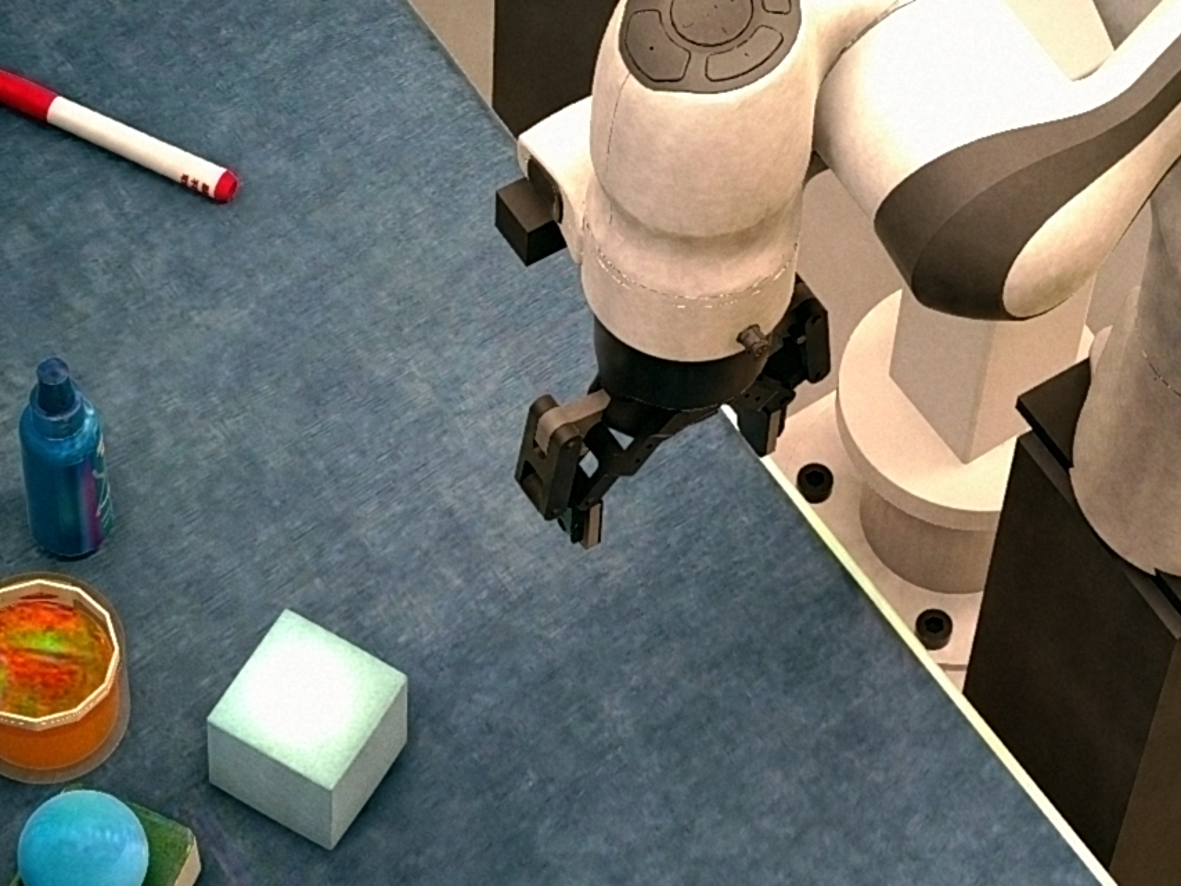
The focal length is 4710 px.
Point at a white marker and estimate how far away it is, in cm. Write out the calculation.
Pixel: (89, 125)
Edge pixels: (50, 106), (235, 190)
Size in pixels = √((235 - 50)² + (190 - 106)²) = 203 px
Real size ≈ 11.1 cm
Distance = focal length × real size / size in pixels = 4710 × 11.1 / 203 = 257.5 cm
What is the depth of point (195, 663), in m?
2.351
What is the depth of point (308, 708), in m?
2.263
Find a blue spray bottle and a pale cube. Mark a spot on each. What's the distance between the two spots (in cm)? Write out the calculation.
Blue spray bottle: at (71, 522), depth ≈ 234.3 cm
Pale cube: at (350, 728), depth ≈ 225.9 cm
Gap in the image plane ≈ 17.5 cm
Depth gap = 234.3 - 225.9 = 8.4 cm
Distance = √(gap in the image plane² + depth gap²) = √(17.5² + 8.4²) = 19.4 cm
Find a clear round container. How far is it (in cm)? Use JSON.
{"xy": [62, 757], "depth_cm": 229.1}
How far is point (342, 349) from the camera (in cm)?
244.9
